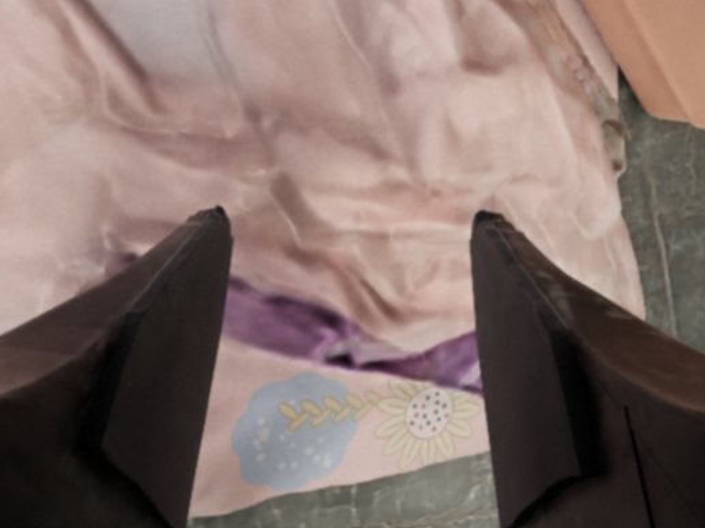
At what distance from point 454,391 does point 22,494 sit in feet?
1.138

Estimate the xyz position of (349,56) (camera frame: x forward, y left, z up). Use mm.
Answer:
(340, 1, 103)

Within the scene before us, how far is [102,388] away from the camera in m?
0.088

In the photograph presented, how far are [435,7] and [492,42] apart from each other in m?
0.040

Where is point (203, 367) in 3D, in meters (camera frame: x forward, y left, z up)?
(0.132, 0.027, -0.018)

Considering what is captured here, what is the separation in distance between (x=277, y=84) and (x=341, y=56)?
0.119ft

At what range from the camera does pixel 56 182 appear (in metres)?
0.298

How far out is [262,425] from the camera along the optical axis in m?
0.357

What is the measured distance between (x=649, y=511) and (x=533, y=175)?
0.346m

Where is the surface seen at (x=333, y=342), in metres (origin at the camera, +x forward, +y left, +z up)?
(0.363, 0.010, -0.039)

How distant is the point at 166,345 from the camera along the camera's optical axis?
108 mm

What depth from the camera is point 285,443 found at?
0.365 metres

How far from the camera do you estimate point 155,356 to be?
0.337 ft

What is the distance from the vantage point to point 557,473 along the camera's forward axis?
0.091m

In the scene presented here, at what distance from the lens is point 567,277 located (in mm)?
107

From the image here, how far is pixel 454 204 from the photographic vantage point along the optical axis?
1.234ft

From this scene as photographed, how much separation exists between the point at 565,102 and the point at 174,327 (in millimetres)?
337

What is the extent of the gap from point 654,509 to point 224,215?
0.327 feet
